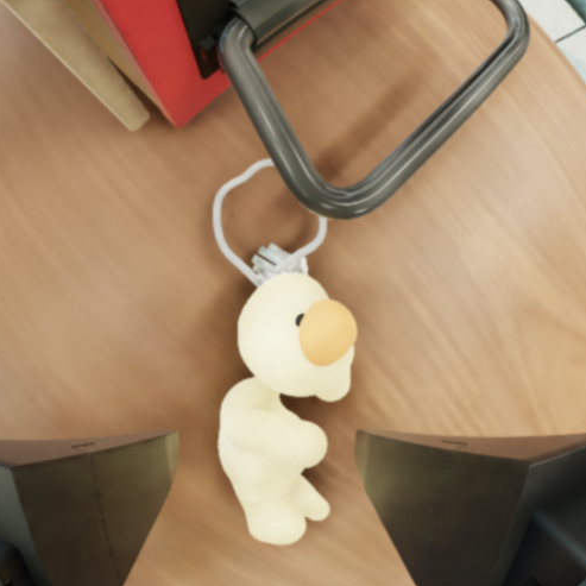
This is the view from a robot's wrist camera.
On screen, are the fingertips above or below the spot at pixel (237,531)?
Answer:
Above
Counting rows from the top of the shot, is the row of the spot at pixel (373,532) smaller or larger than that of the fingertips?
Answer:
Larger
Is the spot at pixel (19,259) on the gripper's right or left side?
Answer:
Left
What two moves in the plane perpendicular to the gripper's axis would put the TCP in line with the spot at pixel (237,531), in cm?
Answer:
1.1 cm left, then 5.3 cm down
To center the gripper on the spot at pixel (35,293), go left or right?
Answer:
Left
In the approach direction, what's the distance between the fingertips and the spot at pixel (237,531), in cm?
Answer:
1.7 cm
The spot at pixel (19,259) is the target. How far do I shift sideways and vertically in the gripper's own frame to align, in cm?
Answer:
9.4 cm left, then 5.6 cm up
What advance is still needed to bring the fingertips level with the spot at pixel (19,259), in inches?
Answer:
0.7 in
